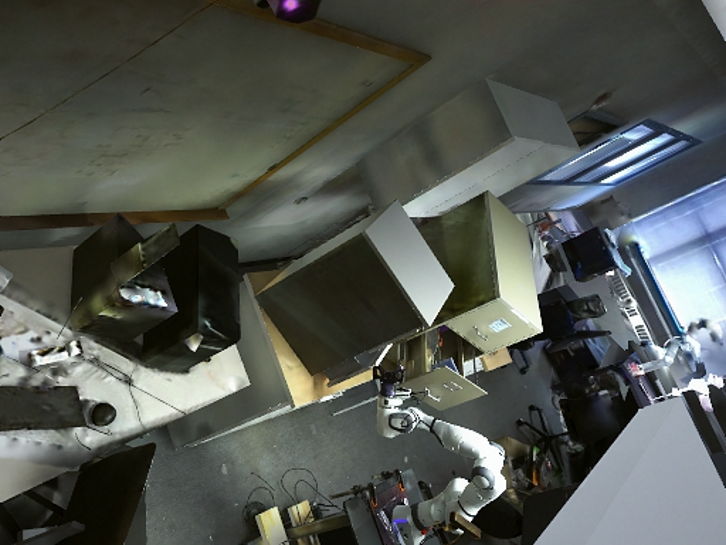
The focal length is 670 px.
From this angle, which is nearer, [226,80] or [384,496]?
[226,80]

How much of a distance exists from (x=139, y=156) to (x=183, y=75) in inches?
18.41

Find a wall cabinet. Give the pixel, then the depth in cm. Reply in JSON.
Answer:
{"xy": [505, 178], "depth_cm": 348.0}

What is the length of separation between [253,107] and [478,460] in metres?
1.688

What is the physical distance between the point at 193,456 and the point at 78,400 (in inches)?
49.54

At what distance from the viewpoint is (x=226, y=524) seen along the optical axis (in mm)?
3487

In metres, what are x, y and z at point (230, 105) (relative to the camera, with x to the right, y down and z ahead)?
(-0.423, -0.532, 2.146)

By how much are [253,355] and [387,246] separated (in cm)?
84.8

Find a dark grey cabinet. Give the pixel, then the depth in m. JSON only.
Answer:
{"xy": [355, 307], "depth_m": 2.830}

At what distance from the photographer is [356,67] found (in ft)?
7.381

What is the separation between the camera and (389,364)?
3.602 meters

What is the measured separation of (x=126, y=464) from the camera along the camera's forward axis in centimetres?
220.2

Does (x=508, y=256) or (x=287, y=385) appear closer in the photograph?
(x=287, y=385)

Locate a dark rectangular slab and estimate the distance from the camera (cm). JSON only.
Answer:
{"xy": [41, 410], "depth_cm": 224.8}

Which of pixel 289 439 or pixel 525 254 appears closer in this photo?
pixel 525 254

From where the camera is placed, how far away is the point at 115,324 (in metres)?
2.467

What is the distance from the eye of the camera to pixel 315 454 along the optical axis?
4.178 m

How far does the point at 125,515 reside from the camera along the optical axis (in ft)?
6.743

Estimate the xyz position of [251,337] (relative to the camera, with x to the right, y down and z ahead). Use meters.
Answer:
(-0.509, 0.295, 3.075)

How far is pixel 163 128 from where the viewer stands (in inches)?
83.10
